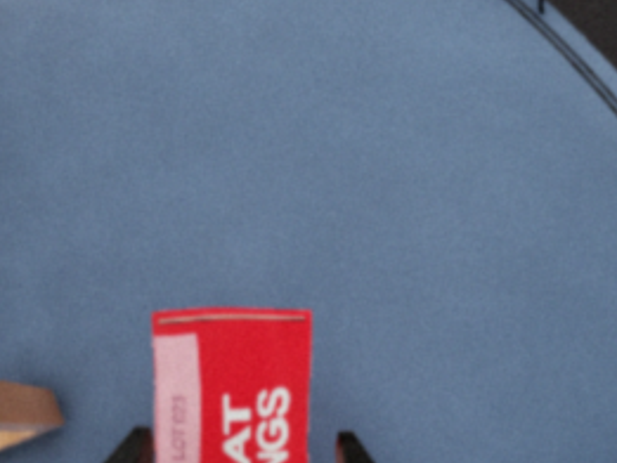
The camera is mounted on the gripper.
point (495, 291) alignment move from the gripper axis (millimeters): right by 136; down by 35
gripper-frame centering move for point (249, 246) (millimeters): left by 5; down by 16
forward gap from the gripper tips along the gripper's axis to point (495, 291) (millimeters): 117
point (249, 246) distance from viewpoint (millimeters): 247
